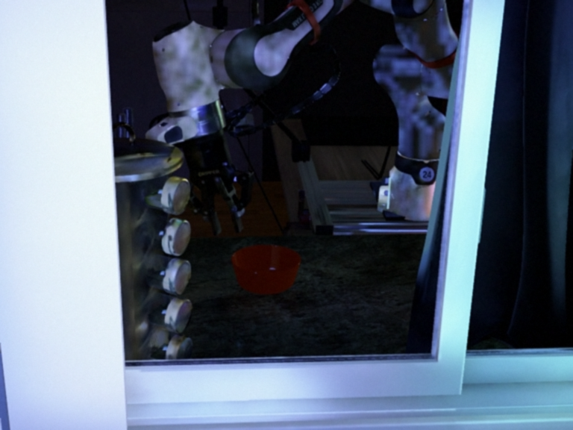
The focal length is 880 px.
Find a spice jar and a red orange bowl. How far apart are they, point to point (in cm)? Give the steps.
Spice jar: at (177, 240), depth ≈ 110.2 cm
Red orange bowl: at (277, 263), depth ≈ 156.2 cm
Offset in the image plane ≈ 13.4 cm
Depth offset = 156.2 - 110.2 = 46.0 cm
Distance = √(offset in the image plane² + depth offset²) = √(13.4² + 46.0²) = 47.9 cm
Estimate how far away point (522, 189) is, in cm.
117.1
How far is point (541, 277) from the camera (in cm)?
119.8
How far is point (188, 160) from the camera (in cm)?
145.4
